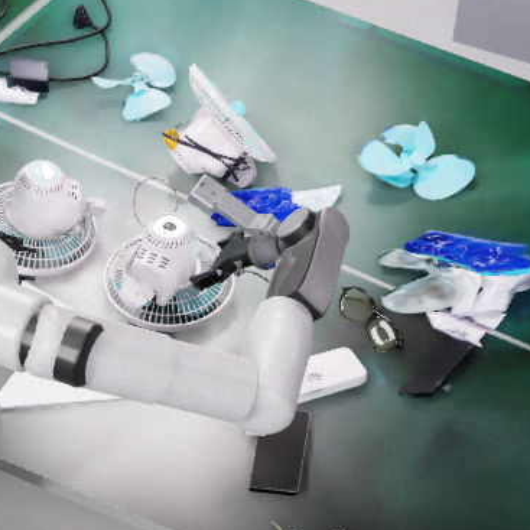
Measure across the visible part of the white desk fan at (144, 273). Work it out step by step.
Real size ≈ 18.1 cm
Endpoints: (108, 301), (197, 235)
Size in the image = √((197 − 108)² + (301 − 235)²) = 111 px
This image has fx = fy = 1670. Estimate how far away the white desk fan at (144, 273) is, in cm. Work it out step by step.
Distance from the camera = focal length × real size ÷ size in the image = 1670 × 18.1 ÷ 111 = 272.3 cm
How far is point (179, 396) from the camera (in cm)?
206.7
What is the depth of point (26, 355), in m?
2.007
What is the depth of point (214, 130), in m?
2.836
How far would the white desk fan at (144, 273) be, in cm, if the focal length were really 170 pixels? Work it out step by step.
Distance from the camera = focal length × real size ÷ size in the image = 170 × 18.1 ÷ 111 = 27.7 cm
